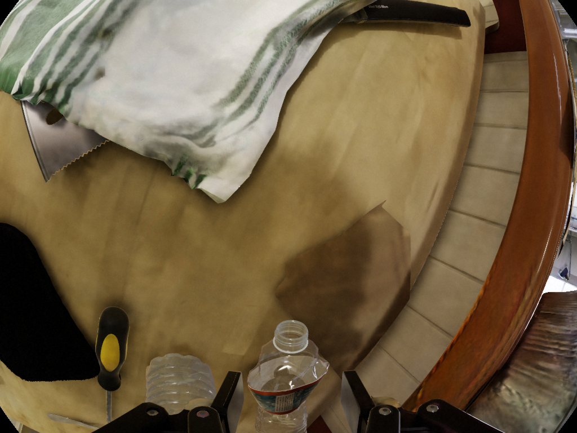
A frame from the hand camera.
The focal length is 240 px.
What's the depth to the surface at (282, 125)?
15.9 centimetres.

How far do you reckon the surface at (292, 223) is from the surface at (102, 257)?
14.6 centimetres.

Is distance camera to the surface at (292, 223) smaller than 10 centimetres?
No.

